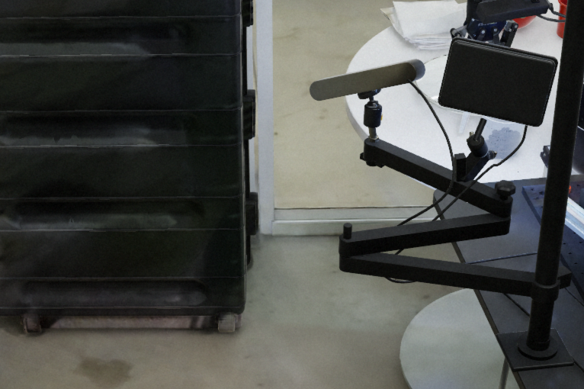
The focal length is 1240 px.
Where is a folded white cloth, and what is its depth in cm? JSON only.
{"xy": [433, 14], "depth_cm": 270.5}
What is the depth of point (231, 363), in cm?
295.0
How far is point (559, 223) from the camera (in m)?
1.544
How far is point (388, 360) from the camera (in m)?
2.946
